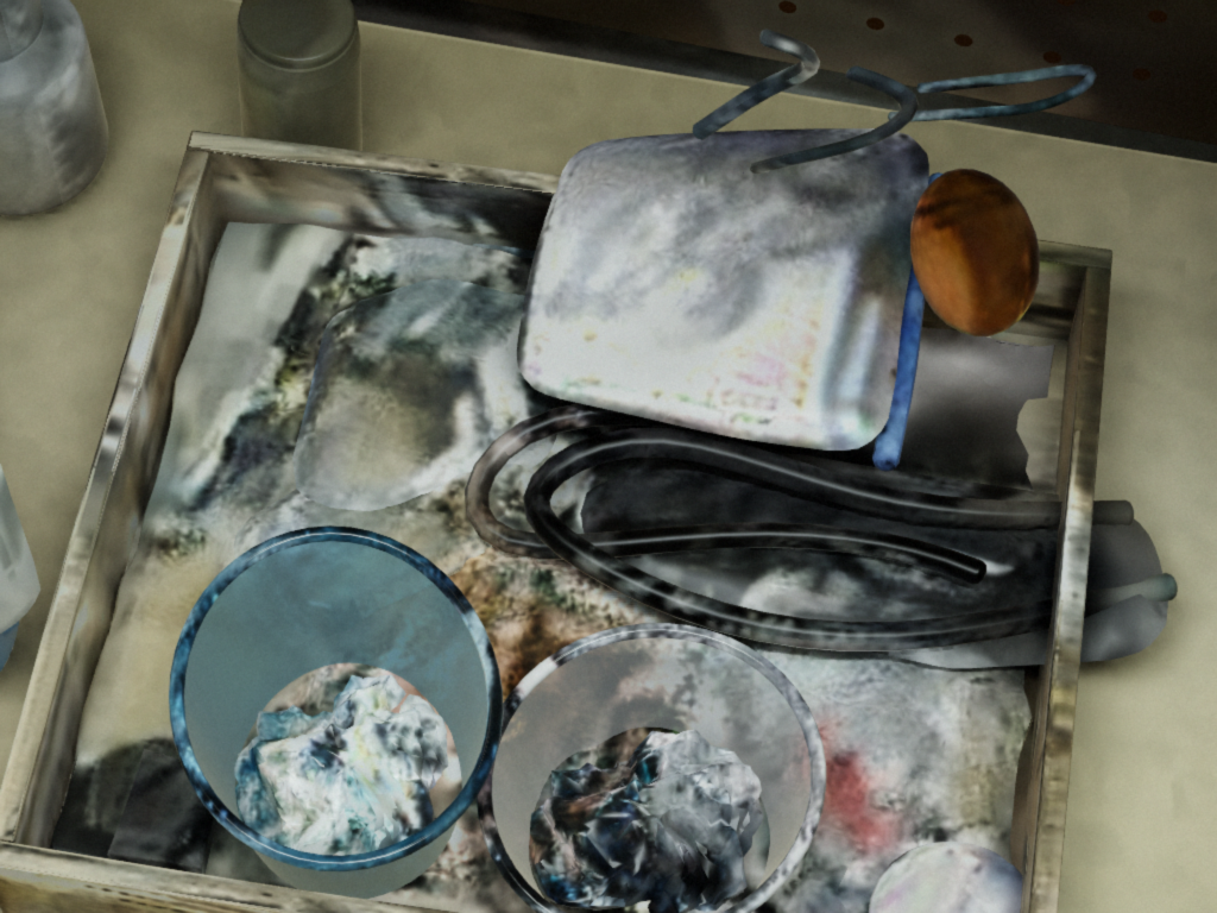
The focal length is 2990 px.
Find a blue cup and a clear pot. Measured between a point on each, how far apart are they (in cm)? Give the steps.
Blue cup: pixel (304, 591), depth ≈ 70.3 cm
Clear pot: pixel (683, 861), depth ≈ 69.0 cm
Gap in the image plane ≈ 10.8 cm
Depth gap = 70.3 - 69.0 = 1.3 cm
Straight-line distance = sqrt(gap in the image plane^2 + depth gap^2) = sqrt(10.8^2 + 1.3^2) = 10.9 cm
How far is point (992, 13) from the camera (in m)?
0.835
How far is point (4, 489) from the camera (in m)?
0.662
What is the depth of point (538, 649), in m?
0.731
